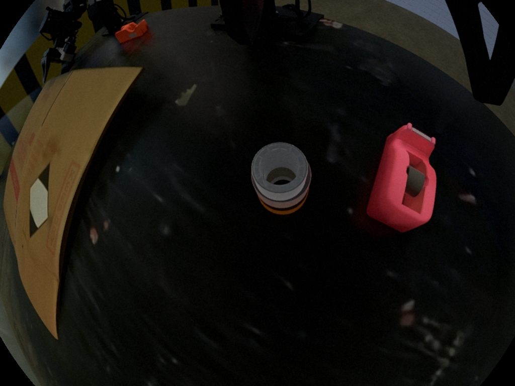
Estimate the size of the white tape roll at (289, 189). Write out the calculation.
Physical size: about 3.9 cm
Edges: (279, 142), (279, 200)
Size in pixels = 200 - 142 = 58 px
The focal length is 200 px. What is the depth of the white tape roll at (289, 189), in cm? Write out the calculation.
Depth = focal length * physical size / size in pixels = 200 * 3.9 / 58 = 13.4 cm
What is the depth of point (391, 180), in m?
0.14
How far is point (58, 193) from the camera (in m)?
0.20
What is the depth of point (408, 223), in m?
0.14
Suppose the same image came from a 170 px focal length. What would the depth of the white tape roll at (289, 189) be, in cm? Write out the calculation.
Depth = focal length * physical size / size in pixels = 170 * 3.9 / 58 = 11.4 cm
